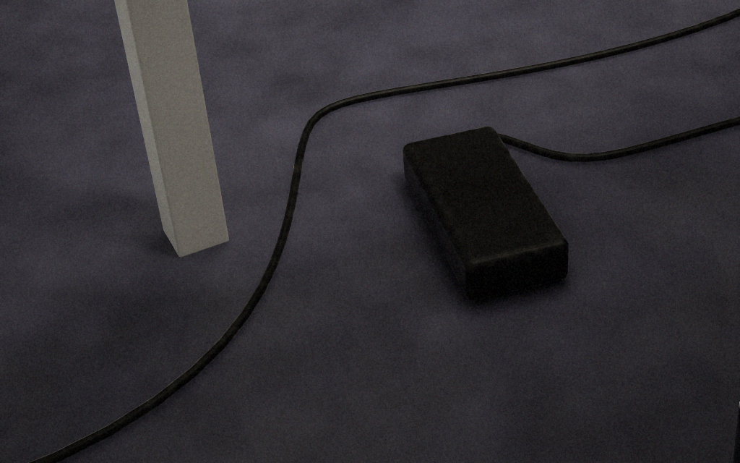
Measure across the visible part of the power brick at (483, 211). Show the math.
Physical size: about 7.8 cm
Edges: (435, 237), (531, 187)
Size in the image = sqrt((531 - 435)^2 + (237 - 187)^2) = 108 px
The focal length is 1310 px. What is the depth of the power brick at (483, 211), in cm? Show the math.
Depth = focal length * physical size / size in the image = 1310 * 7.8 / 108 = 94.6 cm
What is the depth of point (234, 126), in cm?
110.3
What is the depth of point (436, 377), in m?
0.848
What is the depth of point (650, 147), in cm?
102.6
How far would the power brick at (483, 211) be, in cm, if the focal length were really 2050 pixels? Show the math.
Depth = focal length * physical size / size in the image = 2050 * 7.8 / 108 = 148.1 cm
